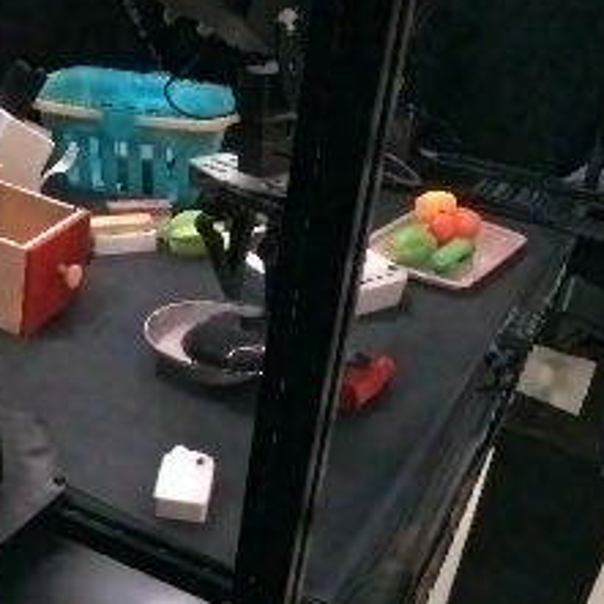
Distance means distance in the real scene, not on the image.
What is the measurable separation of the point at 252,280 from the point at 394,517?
1.193 feet

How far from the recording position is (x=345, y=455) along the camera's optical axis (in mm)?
720

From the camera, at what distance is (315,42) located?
22.5 cm

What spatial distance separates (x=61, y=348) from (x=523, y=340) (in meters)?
0.42

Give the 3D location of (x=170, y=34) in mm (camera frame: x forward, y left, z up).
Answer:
(1593, 231, 460)

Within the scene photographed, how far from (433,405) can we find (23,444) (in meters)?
0.36

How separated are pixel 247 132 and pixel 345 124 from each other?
505 mm

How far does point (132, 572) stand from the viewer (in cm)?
56.8

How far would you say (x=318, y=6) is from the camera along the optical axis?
222mm

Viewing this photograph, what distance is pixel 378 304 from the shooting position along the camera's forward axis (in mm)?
958

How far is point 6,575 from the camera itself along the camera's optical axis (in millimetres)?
548

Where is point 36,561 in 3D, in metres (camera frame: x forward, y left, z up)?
(0.563, 0.173, -0.169)

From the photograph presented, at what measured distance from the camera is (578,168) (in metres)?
1.44

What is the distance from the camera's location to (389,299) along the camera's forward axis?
96.6 centimetres
